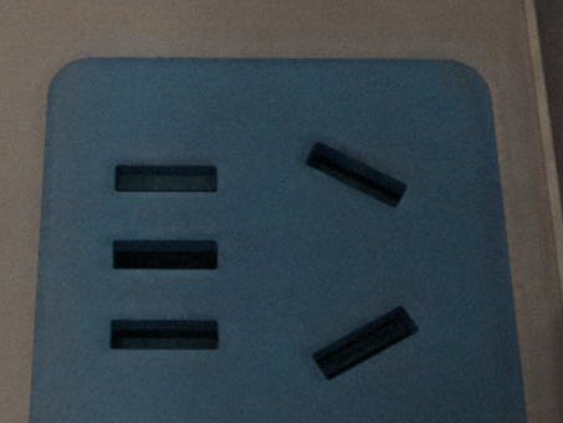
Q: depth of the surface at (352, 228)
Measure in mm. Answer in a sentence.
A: The surface at (352, 228) sits about 108 mm away.
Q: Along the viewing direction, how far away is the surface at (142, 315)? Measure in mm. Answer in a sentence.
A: I'd say 103 mm.
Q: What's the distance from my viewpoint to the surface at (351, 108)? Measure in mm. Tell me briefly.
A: Approximately 113 mm.
